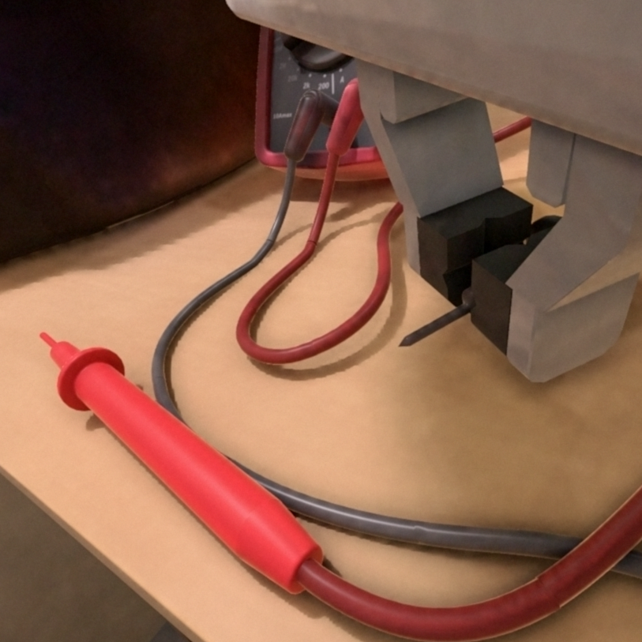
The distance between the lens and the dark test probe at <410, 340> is 3 inches.
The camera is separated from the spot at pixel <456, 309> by 3 inches.
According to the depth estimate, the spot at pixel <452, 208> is 4 inches from the camera.
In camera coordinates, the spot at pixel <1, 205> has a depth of 8 inches.
